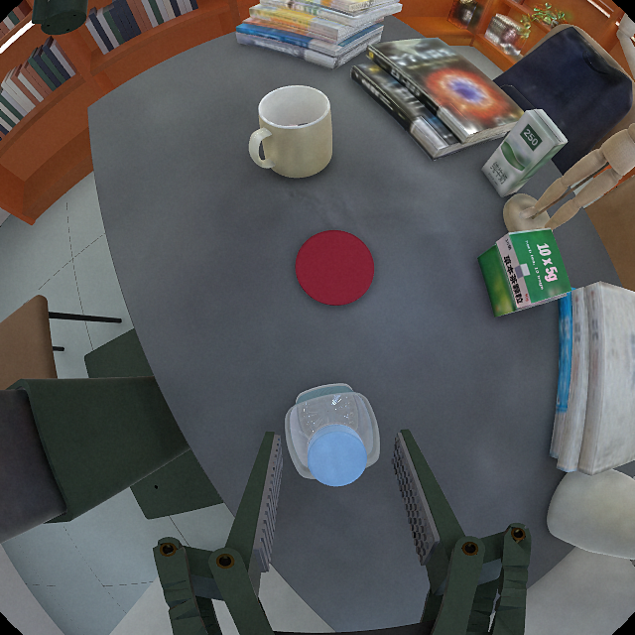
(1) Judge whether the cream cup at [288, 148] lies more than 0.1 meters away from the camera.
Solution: yep
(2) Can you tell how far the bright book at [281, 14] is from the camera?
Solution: 0.331 meters
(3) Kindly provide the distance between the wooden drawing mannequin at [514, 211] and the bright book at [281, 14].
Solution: 0.514 meters
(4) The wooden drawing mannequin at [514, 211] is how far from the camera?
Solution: 0.324 meters
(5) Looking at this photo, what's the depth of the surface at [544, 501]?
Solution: 0.279 meters
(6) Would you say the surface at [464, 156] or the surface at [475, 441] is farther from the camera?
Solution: the surface at [464, 156]
